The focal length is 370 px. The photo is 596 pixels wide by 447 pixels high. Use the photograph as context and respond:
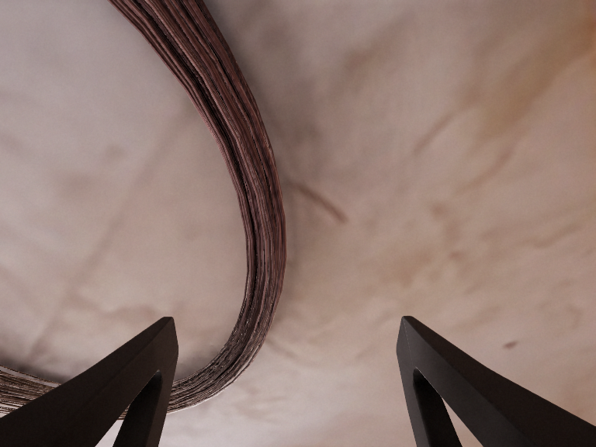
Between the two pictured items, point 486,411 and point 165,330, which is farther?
point 165,330

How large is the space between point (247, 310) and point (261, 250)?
1.37 inches

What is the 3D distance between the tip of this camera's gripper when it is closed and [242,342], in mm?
100

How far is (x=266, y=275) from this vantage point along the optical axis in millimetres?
164

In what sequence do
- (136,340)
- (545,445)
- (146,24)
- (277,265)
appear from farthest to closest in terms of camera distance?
(277,265) > (146,24) > (136,340) > (545,445)

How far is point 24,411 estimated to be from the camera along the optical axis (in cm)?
6.1

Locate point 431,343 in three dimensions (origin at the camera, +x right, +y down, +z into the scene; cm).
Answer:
(3.2, 2.9, 8.9)

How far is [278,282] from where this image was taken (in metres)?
0.186

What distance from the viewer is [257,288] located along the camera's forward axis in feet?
0.567

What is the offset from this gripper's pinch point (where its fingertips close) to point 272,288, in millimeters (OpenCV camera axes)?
(-9, -3, 58)

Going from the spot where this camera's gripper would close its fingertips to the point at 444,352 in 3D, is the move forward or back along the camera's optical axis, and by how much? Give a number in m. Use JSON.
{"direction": "back", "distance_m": 0.028}

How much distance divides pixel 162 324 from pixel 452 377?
0.072m

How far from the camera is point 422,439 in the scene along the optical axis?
9.4 cm

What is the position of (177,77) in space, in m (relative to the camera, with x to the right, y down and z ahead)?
(-0.042, -0.051, 0.131)

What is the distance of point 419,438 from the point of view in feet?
0.314

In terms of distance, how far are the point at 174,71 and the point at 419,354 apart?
119mm

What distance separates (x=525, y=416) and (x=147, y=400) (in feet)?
0.275

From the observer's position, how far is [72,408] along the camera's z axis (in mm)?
62

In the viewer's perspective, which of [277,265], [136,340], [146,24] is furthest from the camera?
[277,265]

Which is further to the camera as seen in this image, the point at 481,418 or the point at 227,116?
the point at 227,116

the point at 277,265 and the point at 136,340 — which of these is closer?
the point at 136,340

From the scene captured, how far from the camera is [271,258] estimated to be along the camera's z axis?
167 millimetres

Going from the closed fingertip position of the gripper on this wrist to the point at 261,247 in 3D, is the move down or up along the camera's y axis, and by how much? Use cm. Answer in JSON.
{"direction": "up", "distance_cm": 2.2}

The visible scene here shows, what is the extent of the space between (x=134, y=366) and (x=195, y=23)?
11.1cm

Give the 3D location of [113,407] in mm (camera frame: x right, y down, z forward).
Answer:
(-36, 36, 72)

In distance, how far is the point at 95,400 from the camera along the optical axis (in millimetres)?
66
